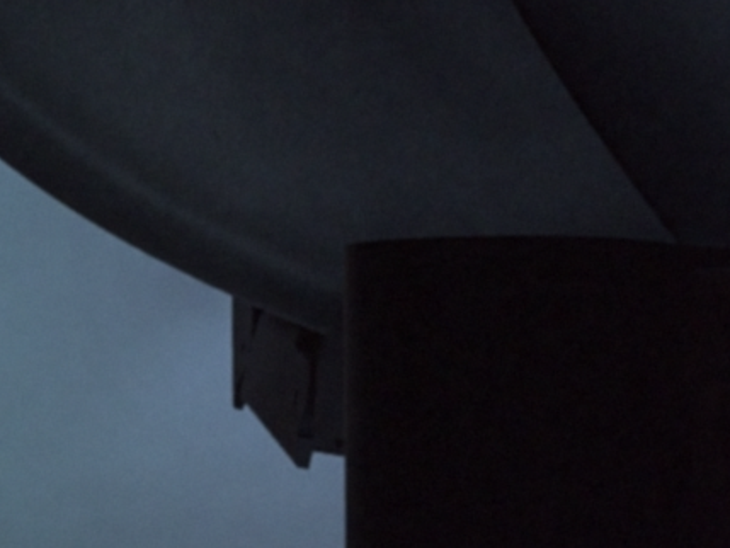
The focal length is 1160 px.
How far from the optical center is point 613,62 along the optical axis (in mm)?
121

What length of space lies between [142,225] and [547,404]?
103 mm

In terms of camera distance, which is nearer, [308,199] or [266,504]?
[308,199]

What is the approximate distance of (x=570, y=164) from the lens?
0.529ft

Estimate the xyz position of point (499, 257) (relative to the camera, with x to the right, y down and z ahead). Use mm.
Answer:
(4, -1, 37)

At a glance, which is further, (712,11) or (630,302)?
(712,11)

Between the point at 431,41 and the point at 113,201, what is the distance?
0.159ft

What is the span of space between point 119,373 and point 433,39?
246mm

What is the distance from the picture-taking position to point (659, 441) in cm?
3.9

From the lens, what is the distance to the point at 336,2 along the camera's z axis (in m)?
0.148

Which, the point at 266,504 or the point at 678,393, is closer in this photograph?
the point at 678,393

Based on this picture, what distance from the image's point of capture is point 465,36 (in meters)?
0.156

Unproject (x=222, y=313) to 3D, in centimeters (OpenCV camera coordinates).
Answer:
(-4.8, 1.3, 38.9)

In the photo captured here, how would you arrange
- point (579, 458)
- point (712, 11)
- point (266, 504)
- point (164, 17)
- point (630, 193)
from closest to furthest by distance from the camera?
point (579, 458)
point (712, 11)
point (164, 17)
point (630, 193)
point (266, 504)

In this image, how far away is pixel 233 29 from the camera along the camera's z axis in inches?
5.56

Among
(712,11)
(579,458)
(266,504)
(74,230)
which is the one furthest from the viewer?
(266,504)

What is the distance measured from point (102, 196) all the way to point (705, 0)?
0.225ft

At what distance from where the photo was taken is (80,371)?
369mm

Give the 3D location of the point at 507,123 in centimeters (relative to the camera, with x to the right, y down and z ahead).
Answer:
(1.9, -2.1, 15.8)

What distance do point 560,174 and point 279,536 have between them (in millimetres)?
270

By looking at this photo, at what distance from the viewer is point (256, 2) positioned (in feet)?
0.470

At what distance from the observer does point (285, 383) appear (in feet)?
0.529
